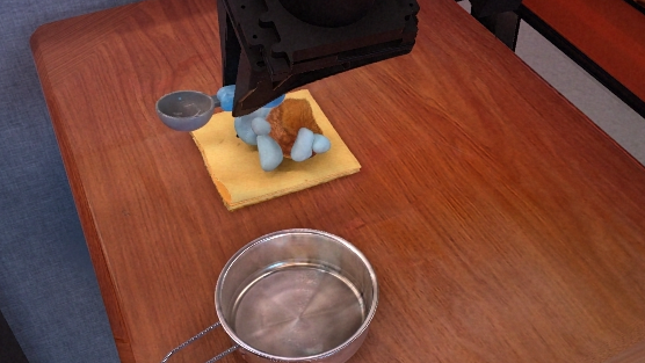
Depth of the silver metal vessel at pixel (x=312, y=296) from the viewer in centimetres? 47.7 cm
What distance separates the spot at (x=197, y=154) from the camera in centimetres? 57.9 cm
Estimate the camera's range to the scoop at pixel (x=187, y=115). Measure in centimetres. 48.1 cm
